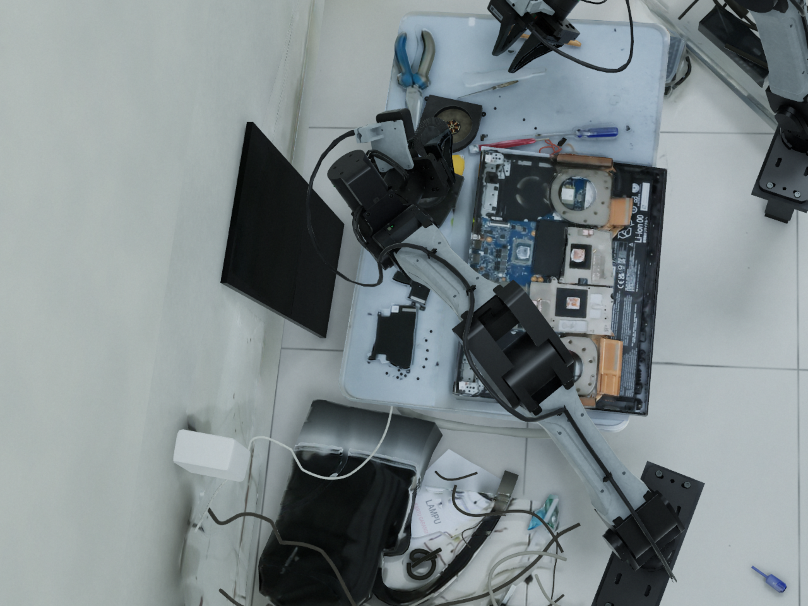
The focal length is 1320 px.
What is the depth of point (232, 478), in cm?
172.0
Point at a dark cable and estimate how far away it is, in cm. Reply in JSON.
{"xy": [241, 514], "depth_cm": 185.6}
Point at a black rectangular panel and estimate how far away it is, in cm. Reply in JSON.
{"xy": [264, 275], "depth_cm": 194.8}
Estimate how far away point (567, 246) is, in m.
1.836
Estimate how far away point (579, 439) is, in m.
1.538
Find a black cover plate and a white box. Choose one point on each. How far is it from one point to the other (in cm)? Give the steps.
Black cover plate: at (391, 321), depth ≈ 188.0 cm
White box: at (230, 461), depth ≈ 166.9 cm
Gap across the image ≈ 26.7 cm
Depth gap = 188.0 − 166.9 = 21.1 cm
Distance = √(gap across the image² + depth gap²) = √(26.7² + 21.1²) = 34.0 cm
